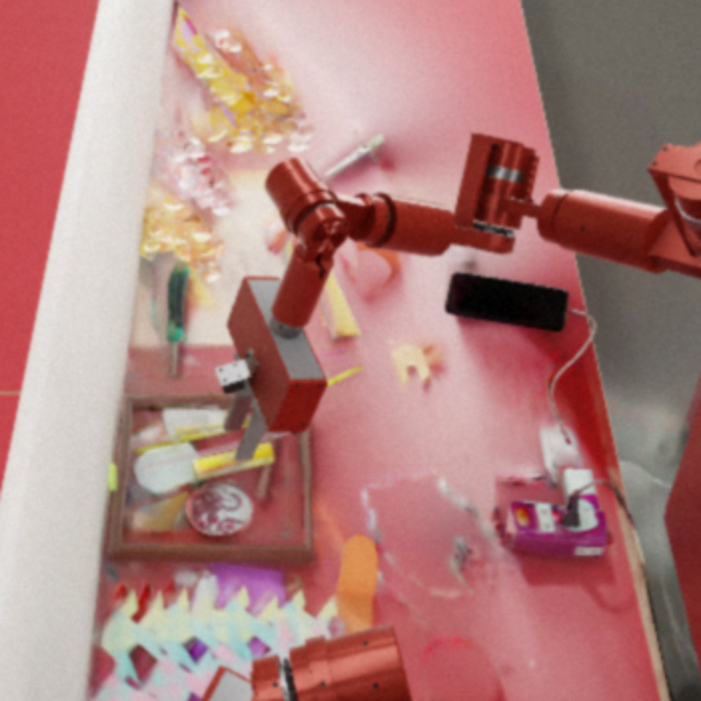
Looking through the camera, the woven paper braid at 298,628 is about 1.43 m away.
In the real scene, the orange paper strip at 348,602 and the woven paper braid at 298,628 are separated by 0.06 m, point to point.
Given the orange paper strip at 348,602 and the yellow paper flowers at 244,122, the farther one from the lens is the yellow paper flowers.
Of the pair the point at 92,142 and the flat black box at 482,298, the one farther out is the flat black box at 482,298.
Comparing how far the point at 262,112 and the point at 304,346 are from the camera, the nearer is the point at 304,346.
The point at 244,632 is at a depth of 1.42 m.
